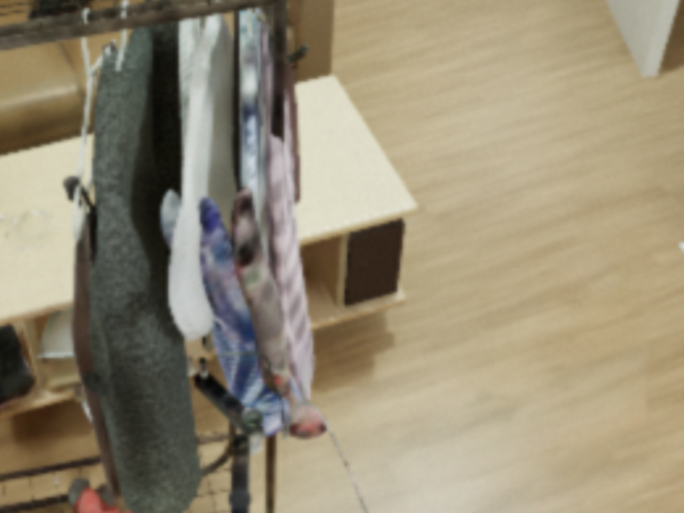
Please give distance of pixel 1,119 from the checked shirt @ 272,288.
1.46m

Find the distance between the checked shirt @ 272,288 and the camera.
1.78m

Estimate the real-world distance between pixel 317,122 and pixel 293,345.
1.05m

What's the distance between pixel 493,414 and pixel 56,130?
1.29m

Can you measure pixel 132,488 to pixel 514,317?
1.49m

